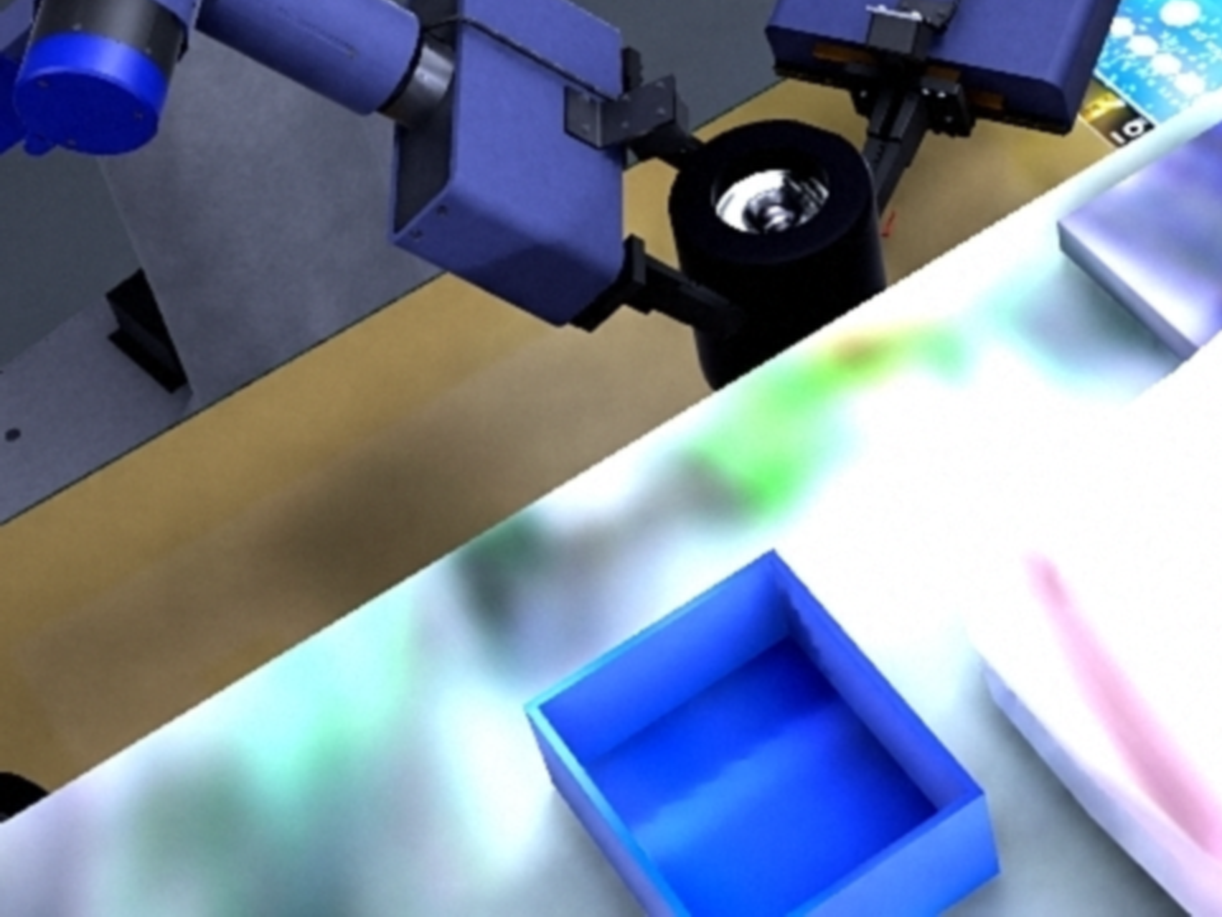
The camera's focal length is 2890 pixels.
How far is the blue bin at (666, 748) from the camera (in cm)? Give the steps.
Physical size ≈ 9.1 cm
Edge pixels: (626, 886), (896, 691)
Size in pixels = √((896 − 626)² + (886 − 691)²) = 333 px
Distance = focal length × physical size ÷ size in pixels = 2890 × 9.1 ÷ 333 = 79.0 cm
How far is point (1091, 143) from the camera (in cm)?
154.6
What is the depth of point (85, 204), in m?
2.758
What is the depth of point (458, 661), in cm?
87.8
